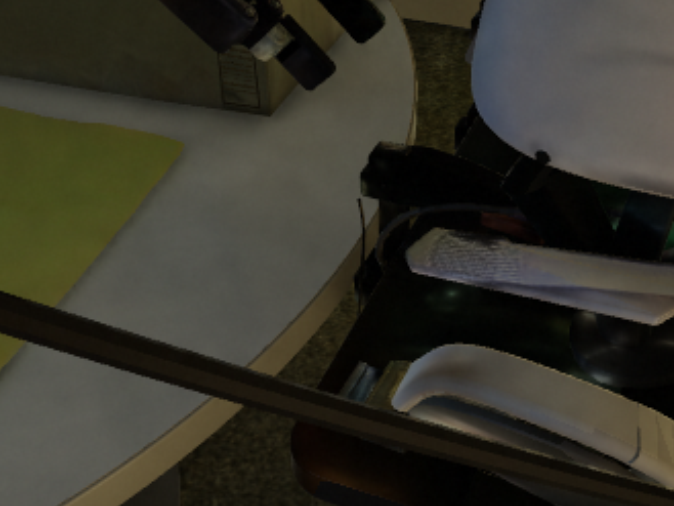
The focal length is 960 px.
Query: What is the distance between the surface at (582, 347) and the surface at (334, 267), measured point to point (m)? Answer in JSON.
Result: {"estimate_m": 0.238}
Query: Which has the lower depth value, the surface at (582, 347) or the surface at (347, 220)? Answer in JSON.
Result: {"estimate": "surface at (582, 347)"}
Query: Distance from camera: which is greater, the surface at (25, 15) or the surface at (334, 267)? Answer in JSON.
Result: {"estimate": "surface at (25, 15)"}
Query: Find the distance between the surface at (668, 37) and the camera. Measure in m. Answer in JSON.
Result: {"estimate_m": 0.314}
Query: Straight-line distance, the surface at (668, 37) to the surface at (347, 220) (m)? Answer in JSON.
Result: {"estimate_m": 0.434}
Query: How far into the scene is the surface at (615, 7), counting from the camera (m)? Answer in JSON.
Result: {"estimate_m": 0.319}
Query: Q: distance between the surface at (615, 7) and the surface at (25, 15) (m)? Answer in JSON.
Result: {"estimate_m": 0.693}
